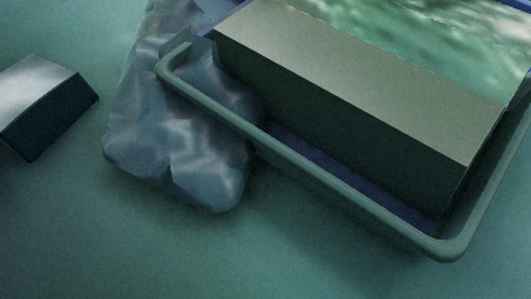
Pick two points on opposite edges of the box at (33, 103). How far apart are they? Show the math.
Physical span ≈ 11.8 cm
Endpoints: (2, 72), (63, 133)
Span in the image = √((63 - 2)² + (133 - 72)²) = 86 px
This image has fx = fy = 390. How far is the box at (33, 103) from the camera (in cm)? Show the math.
Depth = focal length · physical span / span in the image = 390 · 11.8 / 86 = 53.5 cm
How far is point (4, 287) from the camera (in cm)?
39.8
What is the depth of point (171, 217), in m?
0.449
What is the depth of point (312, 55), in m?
0.448
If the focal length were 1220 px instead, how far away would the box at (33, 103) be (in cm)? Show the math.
Depth = focal length · physical span / span in the image = 1220 · 11.8 / 86 = 167.4 cm
